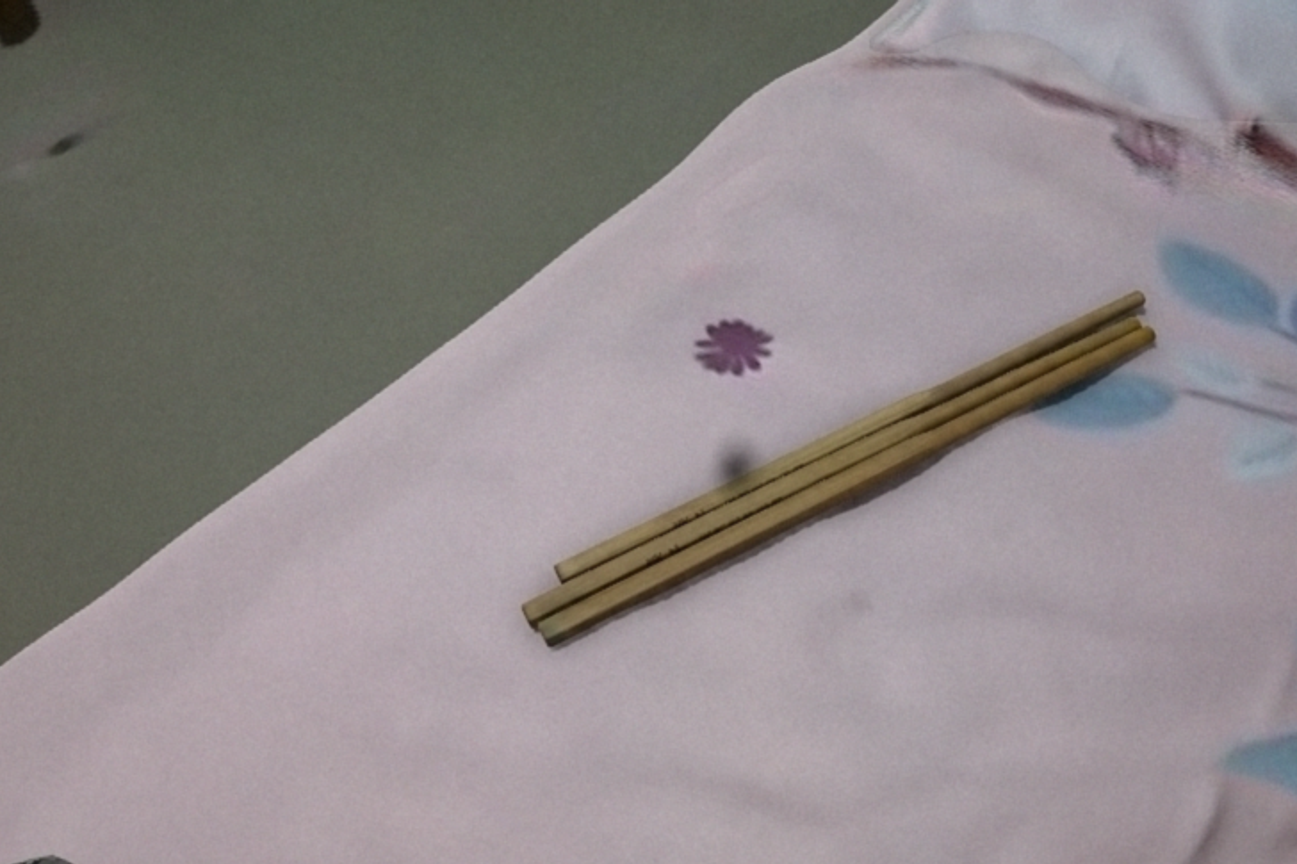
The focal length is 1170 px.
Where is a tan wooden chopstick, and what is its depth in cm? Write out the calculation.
Location: (585, 585)
Edges: (525, 617), (1132, 317)
Apparent size = sqrt((1132 - 525)**2 + (617 - 317)**2) = 677 px
True size ~ 21.4 cm
Distance = focal length * true size / apparent size = 1170 * 21.4 / 677 = 37.0 cm
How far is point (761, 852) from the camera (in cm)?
30.2
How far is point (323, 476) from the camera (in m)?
0.39
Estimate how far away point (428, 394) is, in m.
0.40
